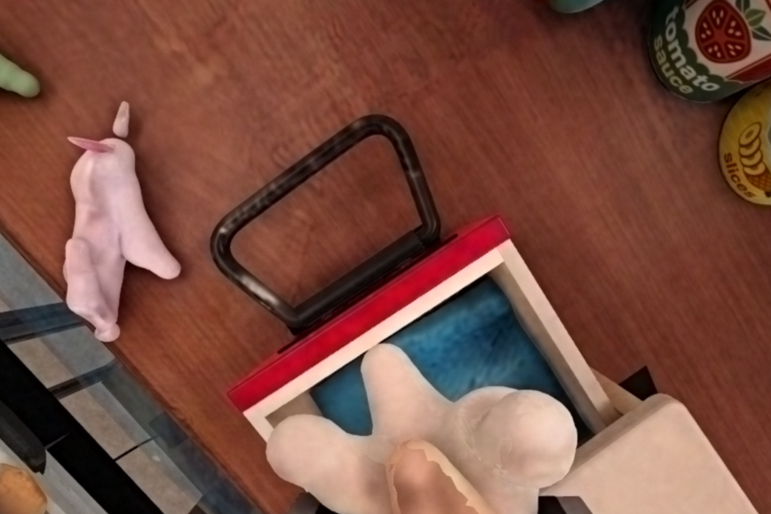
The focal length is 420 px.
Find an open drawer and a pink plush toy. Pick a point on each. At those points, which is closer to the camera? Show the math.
Open drawer: at (266, 400), depth: about 14.7 cm
Pink plush toy: at (94, 250), depth: about 19.7 cm
Compare the depths: 14.7 < 19.7
Closer to the camera: open drawer
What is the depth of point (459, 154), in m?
0.22
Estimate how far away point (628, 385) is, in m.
0.24
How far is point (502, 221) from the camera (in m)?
0.14
